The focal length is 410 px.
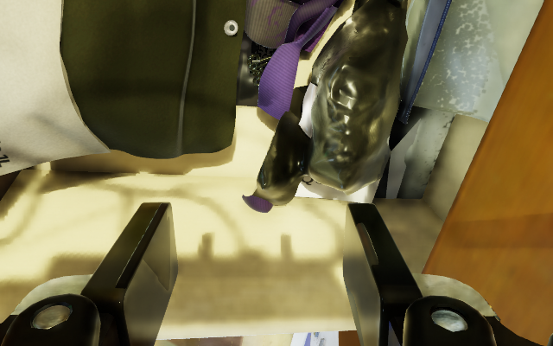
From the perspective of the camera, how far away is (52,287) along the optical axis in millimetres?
73

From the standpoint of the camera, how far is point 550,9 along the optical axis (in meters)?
0.133

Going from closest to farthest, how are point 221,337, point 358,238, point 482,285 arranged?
point 358,238 → point 482,285 → point 221,337

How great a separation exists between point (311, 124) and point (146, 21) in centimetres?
12.9

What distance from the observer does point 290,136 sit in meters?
0.295

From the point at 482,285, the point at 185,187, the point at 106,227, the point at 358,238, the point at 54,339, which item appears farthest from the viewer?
the point at 185,187

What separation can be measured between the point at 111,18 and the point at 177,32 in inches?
1.53

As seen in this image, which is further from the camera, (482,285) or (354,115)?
(354,115)

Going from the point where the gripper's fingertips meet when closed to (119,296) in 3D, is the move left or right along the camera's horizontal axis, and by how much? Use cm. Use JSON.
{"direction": "left", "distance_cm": 2.2}

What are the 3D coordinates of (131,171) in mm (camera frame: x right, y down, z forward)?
(-120, -1, 340)

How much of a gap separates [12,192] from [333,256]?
0.236 meters

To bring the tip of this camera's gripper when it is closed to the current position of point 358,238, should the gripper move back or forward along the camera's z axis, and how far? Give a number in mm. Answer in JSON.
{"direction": "back", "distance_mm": 20}

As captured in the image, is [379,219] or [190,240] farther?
[190,240]

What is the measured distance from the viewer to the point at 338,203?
35.1 centimetres

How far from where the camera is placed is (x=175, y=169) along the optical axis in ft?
1.139

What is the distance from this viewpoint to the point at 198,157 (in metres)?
0.345

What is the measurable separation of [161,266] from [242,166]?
0.268 m

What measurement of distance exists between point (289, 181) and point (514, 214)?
0.547ft

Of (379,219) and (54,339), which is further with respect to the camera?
(379,219)

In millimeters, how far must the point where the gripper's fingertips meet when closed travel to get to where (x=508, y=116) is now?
104

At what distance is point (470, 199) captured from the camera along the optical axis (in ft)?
0.543

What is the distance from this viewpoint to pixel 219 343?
1.700 m

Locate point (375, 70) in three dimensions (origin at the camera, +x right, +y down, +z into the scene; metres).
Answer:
(0.063, -0.065, 0.260)

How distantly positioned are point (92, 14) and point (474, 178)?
0.615 ft

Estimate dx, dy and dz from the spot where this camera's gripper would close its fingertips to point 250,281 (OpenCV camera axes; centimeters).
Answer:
(-1.3, 5.2, 15.0)

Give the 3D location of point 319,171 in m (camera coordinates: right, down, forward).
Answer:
(0.028, -0.001, 0.270)

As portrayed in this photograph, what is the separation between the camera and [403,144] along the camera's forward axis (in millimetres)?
324
